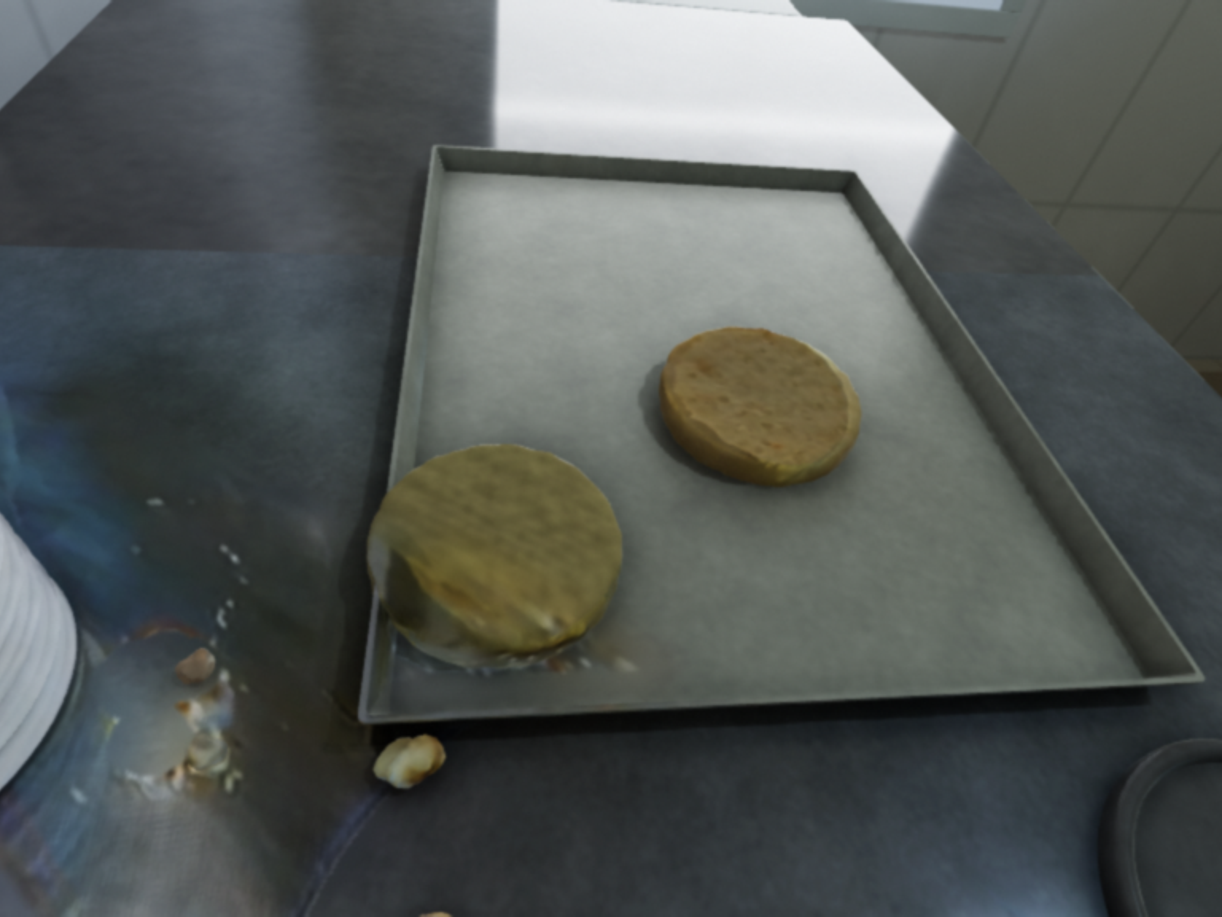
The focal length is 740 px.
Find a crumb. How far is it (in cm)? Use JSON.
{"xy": [396, 761], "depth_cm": 19.0}
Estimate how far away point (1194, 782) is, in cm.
21.5
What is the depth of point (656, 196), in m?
0.424
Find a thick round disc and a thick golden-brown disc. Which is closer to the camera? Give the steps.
Thick round disc: pixel (467, 588), depth ≈ 21.9 cm
Thick golden-brown disc: pixel (716, 379), depth ≈ 29.8 cm
Compare the depths: 21.9 < 29.8
Answer: thick round disc
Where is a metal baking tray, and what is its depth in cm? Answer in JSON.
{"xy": [624, 252], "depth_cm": 37.9}
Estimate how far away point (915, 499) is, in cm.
28.2
